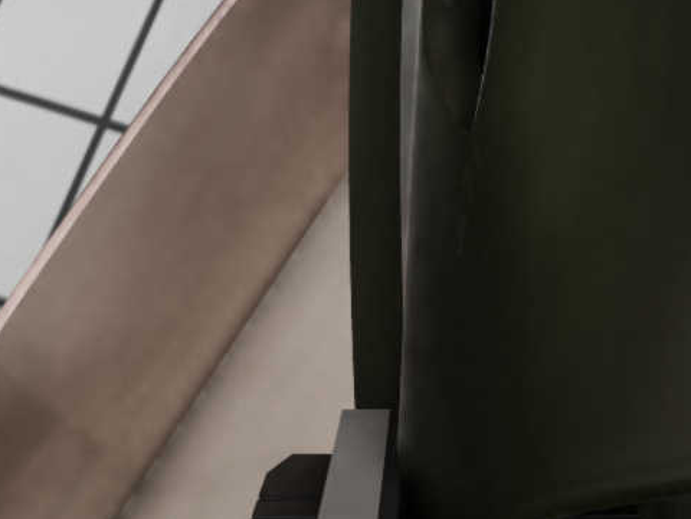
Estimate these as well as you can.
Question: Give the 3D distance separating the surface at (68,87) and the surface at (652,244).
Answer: 22.2 centimetres

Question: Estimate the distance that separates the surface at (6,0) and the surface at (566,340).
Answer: 23.9 centimetres

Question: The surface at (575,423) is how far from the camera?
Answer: 9.0 centimetres

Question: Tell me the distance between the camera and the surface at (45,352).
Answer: 18.4 centimetres

